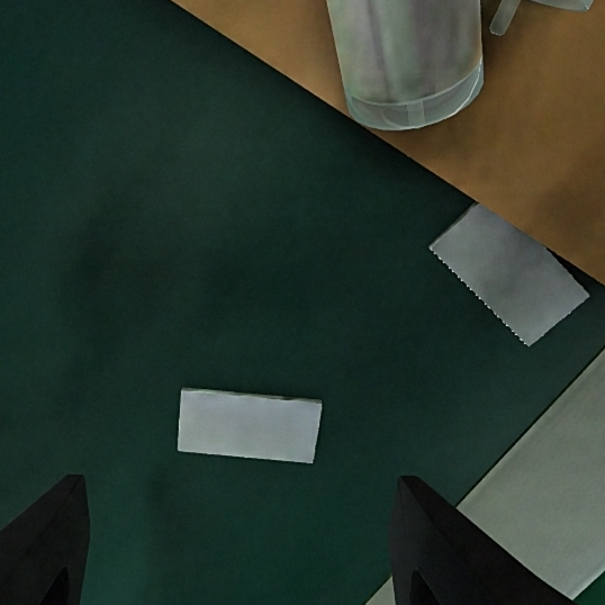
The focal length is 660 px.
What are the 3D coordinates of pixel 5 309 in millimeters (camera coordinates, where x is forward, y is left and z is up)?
(129, 61, -2)

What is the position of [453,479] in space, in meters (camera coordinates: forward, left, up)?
(0.149, -0.033, -0.040)

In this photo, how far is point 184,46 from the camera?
0.12 metres

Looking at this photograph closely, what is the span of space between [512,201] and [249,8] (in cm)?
5.6

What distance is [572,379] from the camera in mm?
143

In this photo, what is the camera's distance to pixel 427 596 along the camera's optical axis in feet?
0.32

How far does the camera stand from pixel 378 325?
5.35 inches

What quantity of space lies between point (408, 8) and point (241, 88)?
1.56 inches

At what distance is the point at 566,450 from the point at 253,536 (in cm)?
7.2

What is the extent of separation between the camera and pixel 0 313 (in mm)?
129

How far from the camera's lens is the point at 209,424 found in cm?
13.9

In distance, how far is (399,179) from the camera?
0.416 ft

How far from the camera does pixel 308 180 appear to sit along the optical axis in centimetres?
12.5

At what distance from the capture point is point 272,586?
0.512ft

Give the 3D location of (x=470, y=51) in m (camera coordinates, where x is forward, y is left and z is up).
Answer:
(0.097, -0.023, 0.034)
